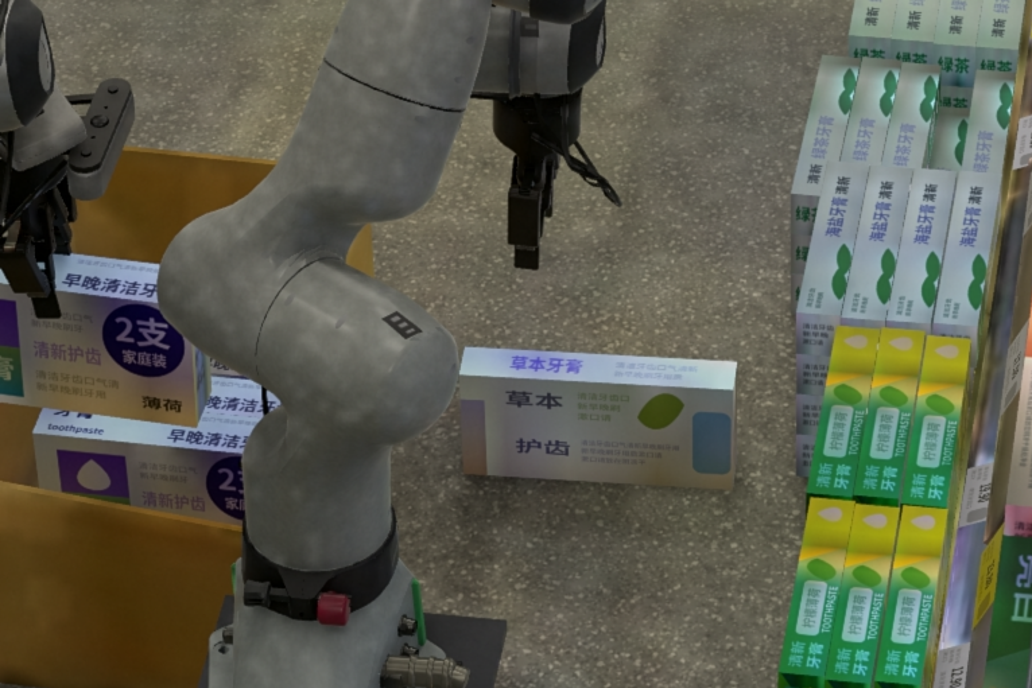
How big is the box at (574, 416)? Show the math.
True size ≈ 24.9 cm
Opposite edges: (460, 410), (736, 426)
Size in the image = √((736 − 460)² + (426 − 410)²) = 276 px
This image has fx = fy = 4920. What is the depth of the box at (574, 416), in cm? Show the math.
Distance = focal length × true size ÷ size in the image = 4920 × 24.9 ÷ 276 = 443.9 cm
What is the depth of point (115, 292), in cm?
398.7
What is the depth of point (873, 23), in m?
4.763
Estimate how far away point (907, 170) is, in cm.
451.4
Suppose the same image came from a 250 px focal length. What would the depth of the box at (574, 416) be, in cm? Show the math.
Distance = focal length × true size ÷ size in the image = 250 × 24.9 ÷ 276 = 22.6 cm
